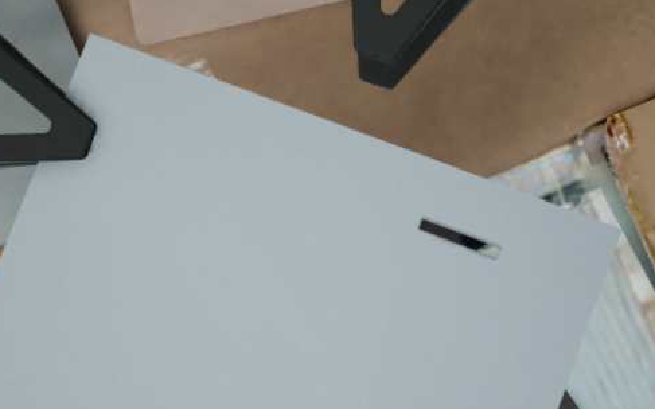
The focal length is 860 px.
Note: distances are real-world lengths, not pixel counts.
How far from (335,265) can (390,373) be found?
0.141ft

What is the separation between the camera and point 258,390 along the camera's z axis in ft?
1.01

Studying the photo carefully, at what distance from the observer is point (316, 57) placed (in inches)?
20.65

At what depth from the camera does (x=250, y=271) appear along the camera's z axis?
12.32 inches

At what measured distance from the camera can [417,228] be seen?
0.31 meters

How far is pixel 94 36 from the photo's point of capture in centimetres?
32.4

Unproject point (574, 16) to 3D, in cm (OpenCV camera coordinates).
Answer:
(14.8, -11.2, 51.4)

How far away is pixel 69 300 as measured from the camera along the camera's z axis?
12.47 inches

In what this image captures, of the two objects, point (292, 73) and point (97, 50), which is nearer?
point (97, 50)

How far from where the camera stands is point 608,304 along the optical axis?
0.50 metres

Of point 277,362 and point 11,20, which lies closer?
point 277,362

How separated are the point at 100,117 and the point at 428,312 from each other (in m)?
0.14

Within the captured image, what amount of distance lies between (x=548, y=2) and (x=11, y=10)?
0.33 metres

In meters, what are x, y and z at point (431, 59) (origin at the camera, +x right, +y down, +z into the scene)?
(0.063, -0.087, 0.519)

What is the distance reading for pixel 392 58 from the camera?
29.5cm

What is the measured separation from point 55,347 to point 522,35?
1.093 ft

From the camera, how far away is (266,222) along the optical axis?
0.31 m

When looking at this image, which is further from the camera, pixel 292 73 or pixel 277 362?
pixel 292 73

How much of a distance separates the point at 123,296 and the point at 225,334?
40mm

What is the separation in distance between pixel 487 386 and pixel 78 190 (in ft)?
0.54

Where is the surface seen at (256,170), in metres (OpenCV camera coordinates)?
(-0.026, -0.013, 0.316)
